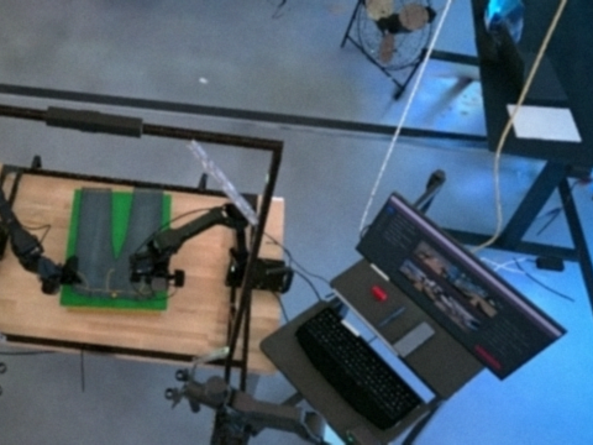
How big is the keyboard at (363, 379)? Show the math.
Real size ~ 44.8 cm
Edges: (309, 319), (401, 421)
Apparent size = sqrt((401 - 309)**2 + (421 - 319)**2) = 137 px
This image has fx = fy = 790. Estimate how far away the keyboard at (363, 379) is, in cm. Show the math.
Distance from the camera = focal length * real size / apparent size = 790 * 44.8 / 137 = 258.3 cm
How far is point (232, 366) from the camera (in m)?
2.675
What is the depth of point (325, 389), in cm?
260.3
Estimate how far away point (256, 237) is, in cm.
208.4
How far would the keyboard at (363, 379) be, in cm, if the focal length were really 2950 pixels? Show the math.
Distance from the camera = focal length * real size / apparent size = 2950 * 44.8 / 137 = 964.7 cm
